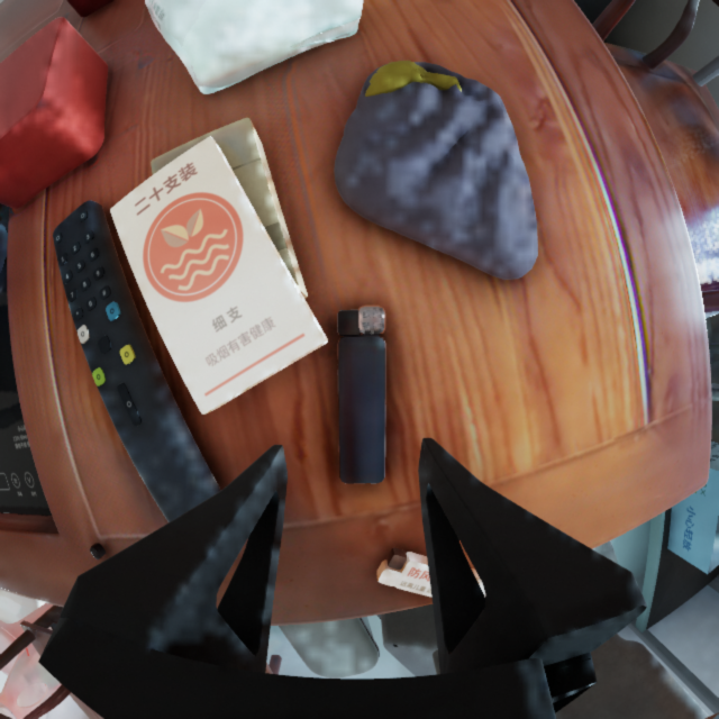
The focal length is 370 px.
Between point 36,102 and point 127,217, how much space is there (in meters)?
0.096

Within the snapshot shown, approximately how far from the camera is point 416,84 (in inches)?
5.24

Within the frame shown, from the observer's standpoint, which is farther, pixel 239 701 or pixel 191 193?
pixel 191 193

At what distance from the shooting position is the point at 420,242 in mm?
156

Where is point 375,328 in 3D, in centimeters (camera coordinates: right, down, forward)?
(0.7, -1.3, 15.4)

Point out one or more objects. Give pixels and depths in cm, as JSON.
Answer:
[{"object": "black lighter", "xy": [355, 449], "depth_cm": 15.5}, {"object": "black remote control", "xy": [129, 349], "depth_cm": 14.7}]

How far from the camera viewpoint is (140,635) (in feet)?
0.106

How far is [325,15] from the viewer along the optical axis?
13.4 centimetres

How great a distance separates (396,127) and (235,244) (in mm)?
85

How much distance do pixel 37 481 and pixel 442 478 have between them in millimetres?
299

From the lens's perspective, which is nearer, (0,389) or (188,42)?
(188,42)

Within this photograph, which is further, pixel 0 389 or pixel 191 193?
pixel 0 389

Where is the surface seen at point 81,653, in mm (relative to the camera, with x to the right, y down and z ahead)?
(-38, 40, 28)

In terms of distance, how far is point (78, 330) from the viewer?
14.7cm

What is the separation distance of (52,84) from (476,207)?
0.225m

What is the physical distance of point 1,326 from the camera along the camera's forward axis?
18.9cm

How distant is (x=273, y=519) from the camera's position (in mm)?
96

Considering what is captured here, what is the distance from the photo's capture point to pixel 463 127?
0.135 metres
